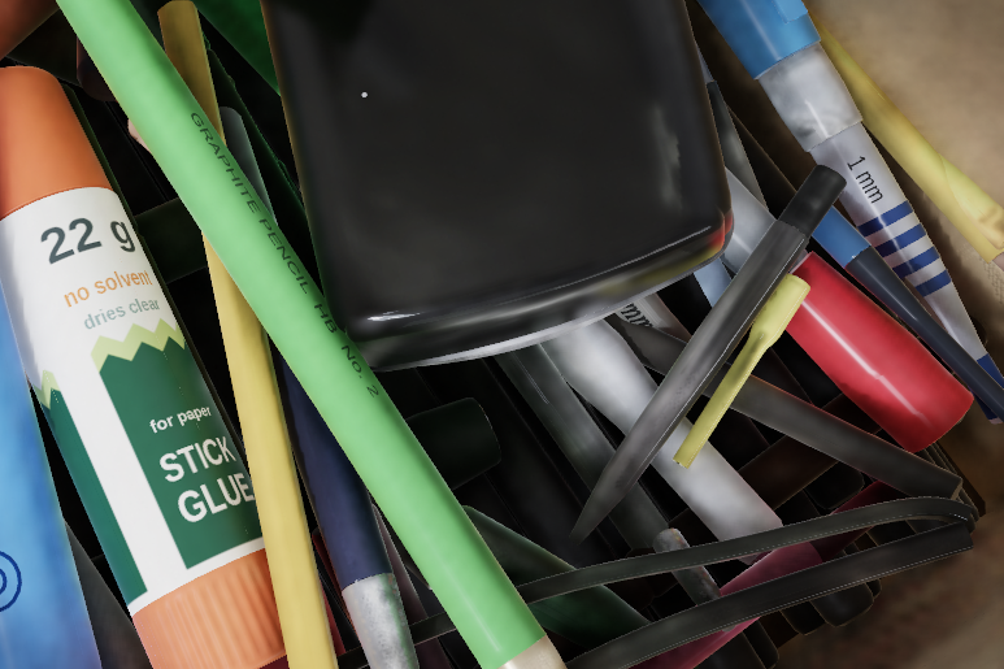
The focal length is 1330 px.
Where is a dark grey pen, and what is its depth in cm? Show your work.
Location: (772, 263)
Edges: (627, 493), (844, 179)
Span in pixels = sqrt((844 - 627)**2 + (493 - 179)**2) = 382 px
Real span ~ 6.0 cm
Distance = focal length * real span / span in pixels = 1330 * 6.0 / 382 = 20.9 cm
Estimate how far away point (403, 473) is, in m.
0.17
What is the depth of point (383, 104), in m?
0.19
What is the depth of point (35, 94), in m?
0.20
